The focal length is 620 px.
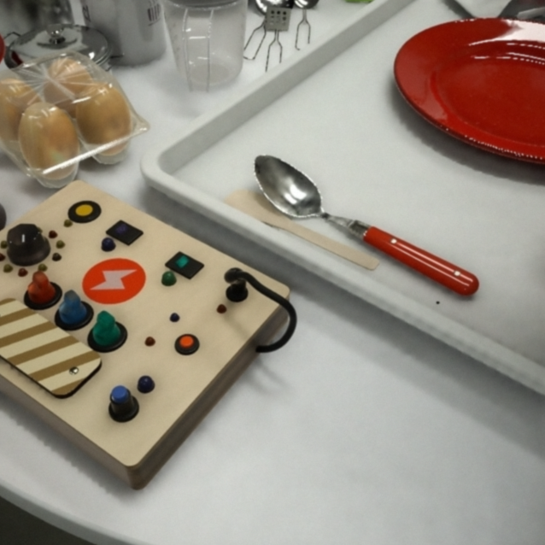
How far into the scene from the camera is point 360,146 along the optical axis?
54.3cm

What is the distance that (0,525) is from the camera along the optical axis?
3.403ft

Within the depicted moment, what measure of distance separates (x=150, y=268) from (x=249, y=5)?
46.9cm

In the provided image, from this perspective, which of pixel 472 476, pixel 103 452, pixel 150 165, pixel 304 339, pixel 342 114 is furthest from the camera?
pixel 342 114

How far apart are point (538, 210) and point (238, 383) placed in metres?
0.28

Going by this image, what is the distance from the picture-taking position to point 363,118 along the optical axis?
1.883 ft

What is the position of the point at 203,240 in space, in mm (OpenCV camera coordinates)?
(-52, -24, 466)

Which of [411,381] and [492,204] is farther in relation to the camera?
[492,204]

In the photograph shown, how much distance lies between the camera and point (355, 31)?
0.66 m

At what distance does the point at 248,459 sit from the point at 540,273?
0.25 metres

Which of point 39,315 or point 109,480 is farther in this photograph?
point 39,315

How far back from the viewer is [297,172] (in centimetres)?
49.4

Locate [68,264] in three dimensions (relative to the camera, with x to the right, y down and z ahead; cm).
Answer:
(-13.4, -0.5, 40.7)

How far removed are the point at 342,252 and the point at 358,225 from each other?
0.03 m

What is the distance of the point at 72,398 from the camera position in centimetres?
33.8

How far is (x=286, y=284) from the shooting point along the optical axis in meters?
0.44

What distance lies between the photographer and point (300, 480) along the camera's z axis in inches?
13.34
